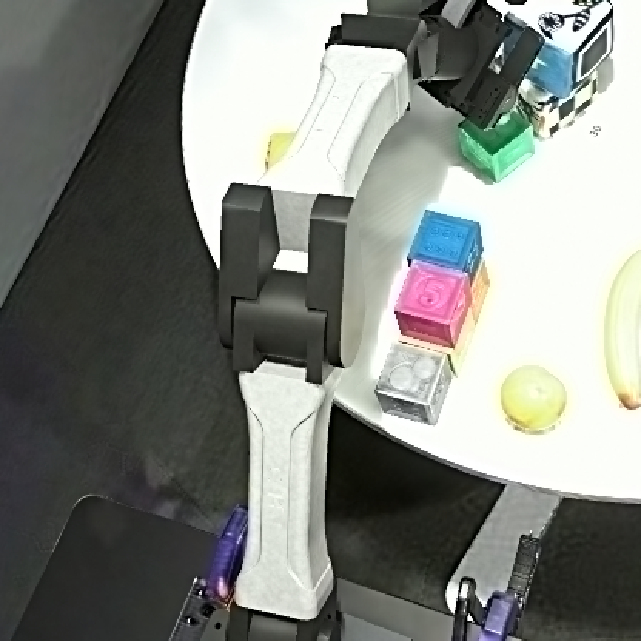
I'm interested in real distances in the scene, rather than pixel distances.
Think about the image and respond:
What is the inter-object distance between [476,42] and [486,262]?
249 millimetres

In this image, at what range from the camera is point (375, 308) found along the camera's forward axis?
132.5 cm

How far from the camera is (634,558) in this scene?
6.231 ft

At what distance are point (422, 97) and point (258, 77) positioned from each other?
193 mm

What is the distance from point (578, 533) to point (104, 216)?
3.233ft

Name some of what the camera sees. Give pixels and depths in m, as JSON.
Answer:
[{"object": "pink block", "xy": [427, 288], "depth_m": 1.204}, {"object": "blue block", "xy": [456, 236], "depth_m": 1.223}, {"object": "grey cube", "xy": [407, 369], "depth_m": 1.231}, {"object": "yellow banana", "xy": [635, 275], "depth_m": 1.247}, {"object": "yellow fruit", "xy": [533, 387], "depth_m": 1.198}]

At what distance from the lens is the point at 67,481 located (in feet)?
6.93

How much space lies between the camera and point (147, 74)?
2.45 meters

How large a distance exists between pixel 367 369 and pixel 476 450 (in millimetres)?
137

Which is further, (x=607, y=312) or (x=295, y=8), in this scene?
(x=295, y=8)

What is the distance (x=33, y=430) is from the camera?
2.17 metres

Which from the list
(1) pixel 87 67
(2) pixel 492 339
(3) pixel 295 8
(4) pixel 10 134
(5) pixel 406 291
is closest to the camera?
(5) pixel 406 291

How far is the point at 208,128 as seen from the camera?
4.807ft

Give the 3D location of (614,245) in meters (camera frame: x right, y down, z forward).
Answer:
(0.291, -0.074, 1.306)

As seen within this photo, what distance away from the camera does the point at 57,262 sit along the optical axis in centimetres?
230.0

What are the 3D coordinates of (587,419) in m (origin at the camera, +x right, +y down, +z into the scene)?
(0.249, 0.092, 1.232)

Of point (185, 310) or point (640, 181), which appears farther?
point (185, 310)

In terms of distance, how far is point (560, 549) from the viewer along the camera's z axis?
1.92m
